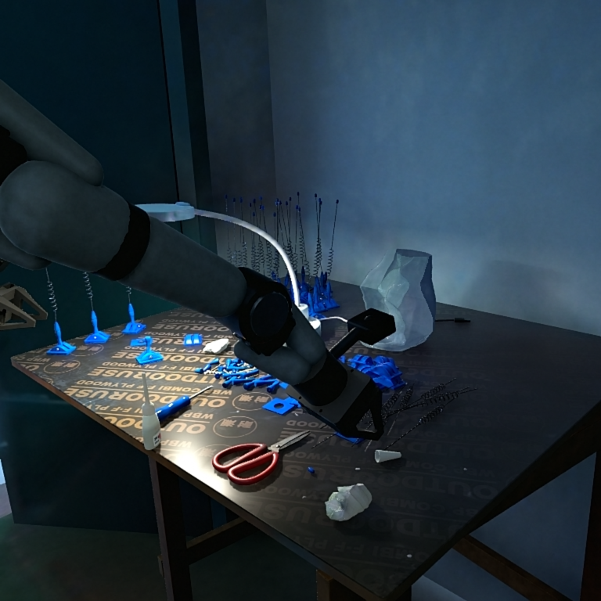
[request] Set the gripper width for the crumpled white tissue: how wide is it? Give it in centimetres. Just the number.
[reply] 3.3
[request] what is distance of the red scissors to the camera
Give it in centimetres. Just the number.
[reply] 77.6
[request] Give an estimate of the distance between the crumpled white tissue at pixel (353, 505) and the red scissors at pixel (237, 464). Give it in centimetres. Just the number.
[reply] 17.2
